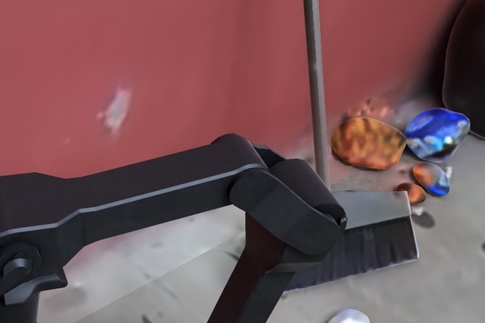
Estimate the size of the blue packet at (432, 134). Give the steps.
Physical size ~ 9.2 cm
Endpoints: (418, 156), (450, 110)
Size in the image = sqrt((450 - 418)**2 + (156 - 110)**2) = 56 px
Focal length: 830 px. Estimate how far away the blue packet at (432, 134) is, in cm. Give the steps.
Distance = focal length * physical size / size in the image = 830 * 9.2 / 56 = 136.4 cm
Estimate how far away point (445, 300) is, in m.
1.187
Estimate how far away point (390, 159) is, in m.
1.372
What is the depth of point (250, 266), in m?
0.735
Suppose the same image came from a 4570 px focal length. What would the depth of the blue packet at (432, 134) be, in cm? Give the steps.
Distance = focal length * physical size / size in the image = 4570 * 9.2 / 56 = 750.8 cm
